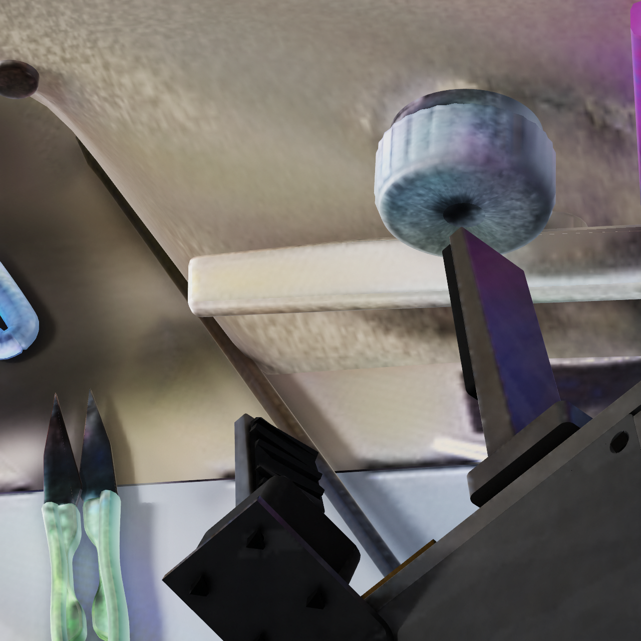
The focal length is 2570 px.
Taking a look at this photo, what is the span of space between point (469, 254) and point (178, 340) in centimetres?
19.5

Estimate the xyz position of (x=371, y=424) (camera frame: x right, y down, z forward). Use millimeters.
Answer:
(14, 29, 703)

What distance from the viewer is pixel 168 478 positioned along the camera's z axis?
27.89 inches

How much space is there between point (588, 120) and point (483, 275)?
7.9 cm

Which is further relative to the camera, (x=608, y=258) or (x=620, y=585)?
(x=608, y=258)

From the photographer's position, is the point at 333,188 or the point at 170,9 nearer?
the point at 170,9

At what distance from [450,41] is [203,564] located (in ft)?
0.535

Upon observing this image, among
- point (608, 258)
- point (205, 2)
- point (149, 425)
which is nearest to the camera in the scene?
point (205, 2)

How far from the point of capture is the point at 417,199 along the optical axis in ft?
1.979

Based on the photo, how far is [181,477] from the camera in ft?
2.321

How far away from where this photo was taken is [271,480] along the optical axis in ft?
1.613

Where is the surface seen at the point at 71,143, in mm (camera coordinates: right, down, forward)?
(-76, -54, 781)

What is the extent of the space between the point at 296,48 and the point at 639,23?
0.275 feet

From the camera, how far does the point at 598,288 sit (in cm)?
62.6

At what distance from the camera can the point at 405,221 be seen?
2.004 ft

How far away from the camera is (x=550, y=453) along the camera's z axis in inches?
18.61

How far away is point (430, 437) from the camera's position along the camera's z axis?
27.44 inches
